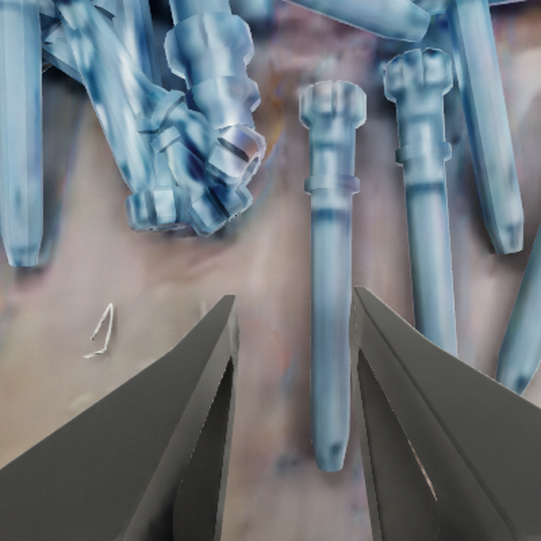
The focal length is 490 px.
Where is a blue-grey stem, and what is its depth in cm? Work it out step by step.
Pixel: (329, 322)
Edges: (332, 82), (332, 472)
Apparent size = 472 − 82 = 390 px
Actual size ≈ 10.0 cm
Distance from the camera = focal length × actual size ÷ apparent size = 490 × 10.0 ÷ 390 = 12.6 cm
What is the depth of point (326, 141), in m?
0.126
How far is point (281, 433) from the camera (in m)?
0.134
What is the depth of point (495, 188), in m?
0.128
